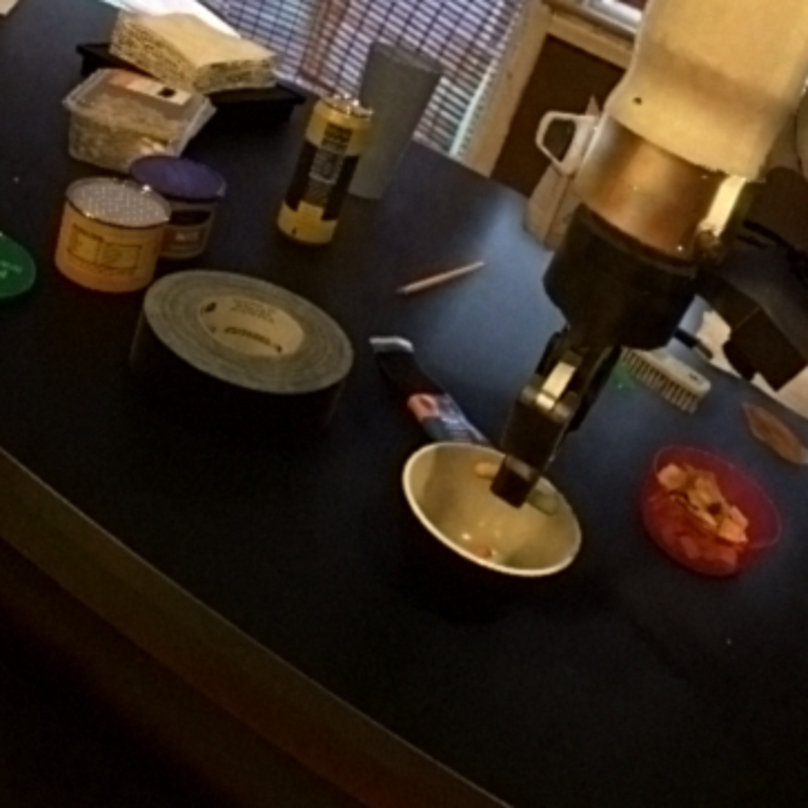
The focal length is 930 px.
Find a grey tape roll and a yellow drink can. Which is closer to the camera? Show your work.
Grey tape roll: at (214, 370), depth ≈ 59.9 cm
Yellow drink can: at (319, 179), depth ≈ 88.3 cm
Comparison: 59.9 < 88.3
Answer: grey tape roll
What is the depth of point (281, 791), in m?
0.72
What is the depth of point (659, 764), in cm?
48.4
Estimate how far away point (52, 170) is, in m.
0.90
